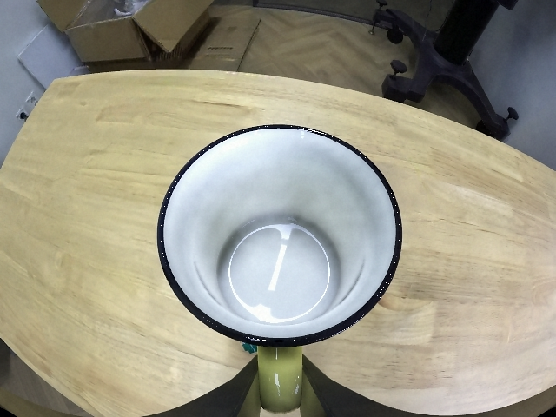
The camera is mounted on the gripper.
### Find the distance between the mug seen at (233,257) and the camera. Measure in m. Number only.
0.164

### point (468,9) vs point (476,300), which is further away
point (468,9)

### What's the distance from my viewpoint to point (472,246)? Measure in m. Number only.
0.255

### Distance of point (454,355) from the lens? Measure in m. Number only.
0.211

### Straight-line distance, point (472,246) to the mug seen at (233,257)? Measure in m. Number only.
0.288

### What distance separates point (300,50) from the camera? Measure in m. Number only.
1.357

### Let me know the depth of point (133,221). Measure in m. Number only.
0.265

### What distance is point (62,387) from the camera at? Measure in m. Number only.
0.186

